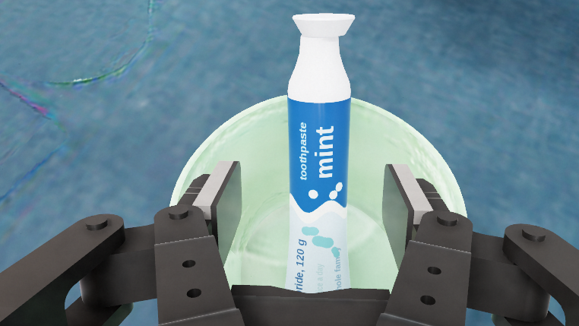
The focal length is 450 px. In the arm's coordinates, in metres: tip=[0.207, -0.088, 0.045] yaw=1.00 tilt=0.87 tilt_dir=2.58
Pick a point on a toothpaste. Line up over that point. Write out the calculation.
Toothpaste: at (326, 162)
Going straight down, the gripper lands at: (312, 293)
Offset right in the picture ≈ 0.007 m
Offset up in the picture ≈ 0.050 m
Picture right, in the arm's axes = (cos(yaw), sin(yaw)) = (cos(1.00), sin(1.00)) = (0.540, 0.841)
Picture up, in the arm's axes = (-sin(yaw), cos(yaw)) = (-0.841, 0.540)
Move = offset right × picture right + offset up × picture up = 0.007 × (0.540, 0.841) + 0.050 × (-0.841, 0.540) = (-0.038, 0.033) m
Target = tip + move = (0.207, -0.088) + (-0.038, 0.033) = (0.169, -0.055) m
Length of the move = √((-0.038)² + 0.033²) = 0.050 m
Lined up to begin with (within 0.02 m)? 0.050 ≥ 0.02, so no
